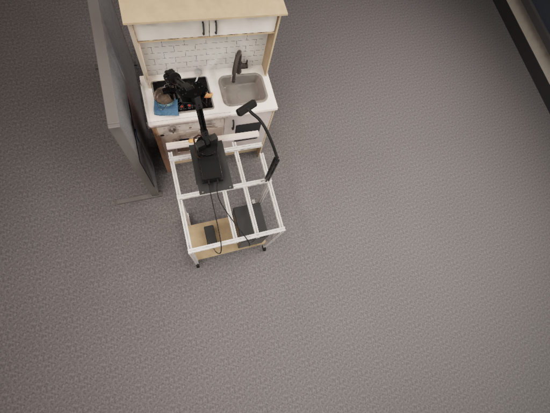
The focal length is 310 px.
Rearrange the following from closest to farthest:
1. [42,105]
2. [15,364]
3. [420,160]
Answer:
[15,364], [42,105], [420,160]

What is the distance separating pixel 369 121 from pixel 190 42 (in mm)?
1597

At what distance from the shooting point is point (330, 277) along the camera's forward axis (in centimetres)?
212.0

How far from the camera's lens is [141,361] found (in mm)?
1782

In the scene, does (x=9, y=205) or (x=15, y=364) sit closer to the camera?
(x=15, y=364)

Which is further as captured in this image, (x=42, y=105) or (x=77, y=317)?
(x=42, y=105)

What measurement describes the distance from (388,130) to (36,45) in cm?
266.6

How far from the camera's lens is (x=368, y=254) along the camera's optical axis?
221.8 centimetres

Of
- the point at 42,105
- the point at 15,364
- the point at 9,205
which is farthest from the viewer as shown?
the point at 42,105

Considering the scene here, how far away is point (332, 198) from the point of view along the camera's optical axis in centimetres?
227.8

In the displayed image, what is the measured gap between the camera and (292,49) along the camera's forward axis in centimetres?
256.6

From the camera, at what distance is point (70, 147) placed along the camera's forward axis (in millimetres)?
2022

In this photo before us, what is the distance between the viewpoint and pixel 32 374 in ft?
5.484

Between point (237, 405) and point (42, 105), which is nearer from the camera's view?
point (237, 405)

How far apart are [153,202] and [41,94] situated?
1064 millimetres

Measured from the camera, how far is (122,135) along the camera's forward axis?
1245 mm

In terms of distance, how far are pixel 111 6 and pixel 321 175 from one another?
164.6 centimetres

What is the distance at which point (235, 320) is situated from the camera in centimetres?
193.5

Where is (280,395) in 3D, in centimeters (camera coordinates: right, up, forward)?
(3.4, -114.4, 187.2)

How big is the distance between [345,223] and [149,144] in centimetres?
148.3

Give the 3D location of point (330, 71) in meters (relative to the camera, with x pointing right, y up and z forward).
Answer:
(0.460, 1.128, 2.580)

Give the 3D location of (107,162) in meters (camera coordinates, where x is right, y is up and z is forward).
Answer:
(-1.106, 0.293, 2.042)

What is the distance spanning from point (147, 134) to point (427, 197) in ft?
7.042
